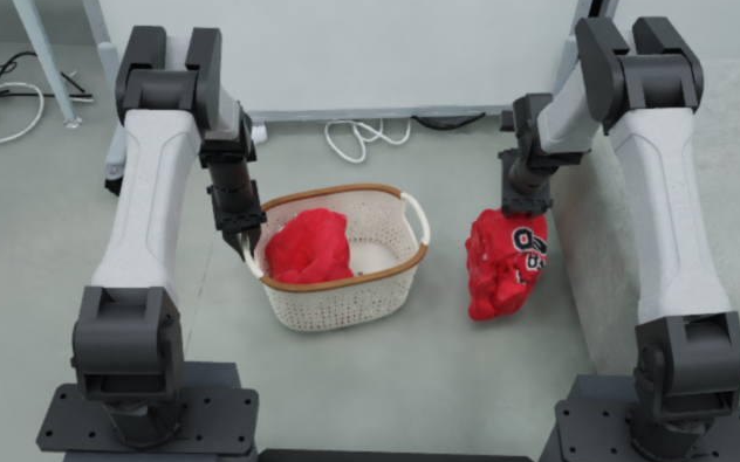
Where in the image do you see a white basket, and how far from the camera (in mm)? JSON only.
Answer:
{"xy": [392, 282], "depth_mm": 1137}

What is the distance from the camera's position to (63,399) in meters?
0.668

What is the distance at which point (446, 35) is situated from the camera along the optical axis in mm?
1429

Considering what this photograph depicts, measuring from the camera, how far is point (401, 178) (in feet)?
4.903

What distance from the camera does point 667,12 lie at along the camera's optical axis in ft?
4.656

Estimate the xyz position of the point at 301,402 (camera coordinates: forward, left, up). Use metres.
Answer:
(1.101, 0.111, -0.283)

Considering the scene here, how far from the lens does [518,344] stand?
1.187 meters

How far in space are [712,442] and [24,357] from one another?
1.056 meters

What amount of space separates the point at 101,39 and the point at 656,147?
1.134 m

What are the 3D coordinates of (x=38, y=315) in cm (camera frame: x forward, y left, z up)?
(122.1, 58.7, -15.1)

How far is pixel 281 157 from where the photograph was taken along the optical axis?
1.537 metres

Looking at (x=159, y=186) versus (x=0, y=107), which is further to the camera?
(x=0, y=107)

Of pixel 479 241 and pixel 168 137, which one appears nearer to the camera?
pixel 168 137

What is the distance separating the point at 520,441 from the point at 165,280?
0.686 m

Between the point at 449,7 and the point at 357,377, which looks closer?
the point at 357,377

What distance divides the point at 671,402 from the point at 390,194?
730 millimetres

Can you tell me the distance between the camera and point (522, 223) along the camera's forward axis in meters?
1.106

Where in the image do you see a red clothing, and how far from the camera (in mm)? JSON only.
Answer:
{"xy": [494, 246], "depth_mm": 1107}

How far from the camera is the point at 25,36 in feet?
6.113
